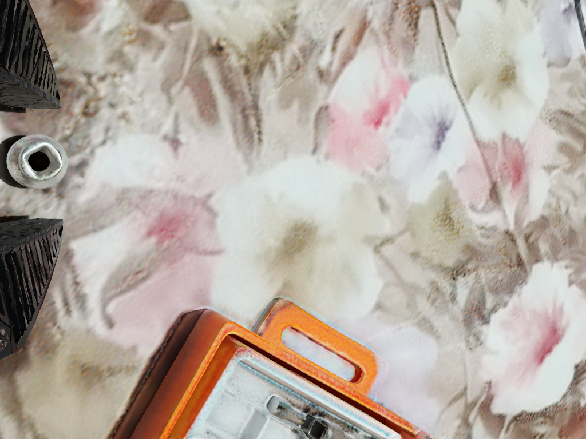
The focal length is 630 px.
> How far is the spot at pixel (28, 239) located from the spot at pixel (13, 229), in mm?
13 mm
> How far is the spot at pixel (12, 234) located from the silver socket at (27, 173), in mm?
36 mm
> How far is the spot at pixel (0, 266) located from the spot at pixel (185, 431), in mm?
99 mm
